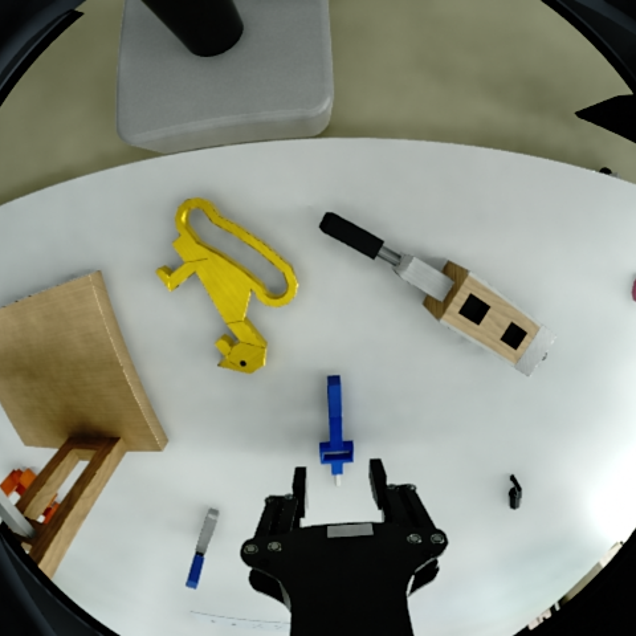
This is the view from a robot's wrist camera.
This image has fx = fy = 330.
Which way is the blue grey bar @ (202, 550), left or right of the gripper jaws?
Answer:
Should be left.
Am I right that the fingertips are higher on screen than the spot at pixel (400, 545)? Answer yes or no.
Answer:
Yes.
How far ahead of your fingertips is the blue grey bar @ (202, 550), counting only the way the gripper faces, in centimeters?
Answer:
Roughly 2.0 centimeters ahead of the tips.
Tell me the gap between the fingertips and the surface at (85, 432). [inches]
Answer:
Around 7.2 inches, I'd say.
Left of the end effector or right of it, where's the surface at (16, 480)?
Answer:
The surface at (16, 480)? left.
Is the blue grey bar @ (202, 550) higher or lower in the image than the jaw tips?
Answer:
The blue grey bar @ (202, 550) is lower in the image.
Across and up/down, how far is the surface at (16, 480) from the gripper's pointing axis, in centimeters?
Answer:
It's 34.7 centimeters left and 9.4 centimeters down in the gripper's frame.
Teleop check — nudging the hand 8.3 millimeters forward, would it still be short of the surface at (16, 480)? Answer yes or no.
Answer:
yes
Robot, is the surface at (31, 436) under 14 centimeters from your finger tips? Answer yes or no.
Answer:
no
